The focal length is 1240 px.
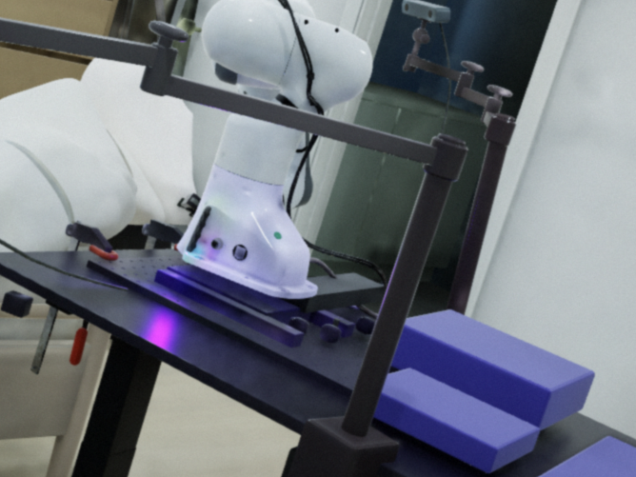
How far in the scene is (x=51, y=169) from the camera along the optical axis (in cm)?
211.7

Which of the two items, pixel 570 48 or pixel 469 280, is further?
pixel 570 48

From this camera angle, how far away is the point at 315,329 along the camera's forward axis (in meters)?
1.857

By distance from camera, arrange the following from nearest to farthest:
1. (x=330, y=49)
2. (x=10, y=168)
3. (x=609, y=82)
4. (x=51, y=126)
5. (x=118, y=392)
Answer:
1. (x=330, y=49)
2. (x=118, y=392)
3. (x=10, y=168)
4. (x=51, y=126)
5. (x=609, y=82)

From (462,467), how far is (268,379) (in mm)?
273

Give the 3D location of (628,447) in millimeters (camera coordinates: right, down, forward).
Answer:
(437, 295, 1739)

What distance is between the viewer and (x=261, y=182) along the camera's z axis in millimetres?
1818

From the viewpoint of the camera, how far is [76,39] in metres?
1.174

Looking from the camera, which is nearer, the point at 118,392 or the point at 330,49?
the point at 330,49

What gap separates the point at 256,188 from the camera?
1.814m

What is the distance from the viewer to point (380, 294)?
206.5 centimetres

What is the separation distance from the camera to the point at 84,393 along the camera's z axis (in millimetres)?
2422

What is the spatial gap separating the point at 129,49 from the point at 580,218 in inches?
103.54

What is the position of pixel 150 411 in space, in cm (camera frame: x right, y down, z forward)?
(-46.5, 48.3, 346.4)

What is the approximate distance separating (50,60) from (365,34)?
1.075m

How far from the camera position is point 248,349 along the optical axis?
1.689 metres

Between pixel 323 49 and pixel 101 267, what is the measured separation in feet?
1.484

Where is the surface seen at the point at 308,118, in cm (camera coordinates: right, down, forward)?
(-0.9, -12.5, 128.7)

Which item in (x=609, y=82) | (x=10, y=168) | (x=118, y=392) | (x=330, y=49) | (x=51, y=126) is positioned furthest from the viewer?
(x=609, y=82)

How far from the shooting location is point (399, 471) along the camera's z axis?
4.647ft

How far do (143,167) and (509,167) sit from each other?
1.452 meters

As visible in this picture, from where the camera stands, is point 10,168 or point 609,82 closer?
point 10,168

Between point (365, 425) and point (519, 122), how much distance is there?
2495 mm
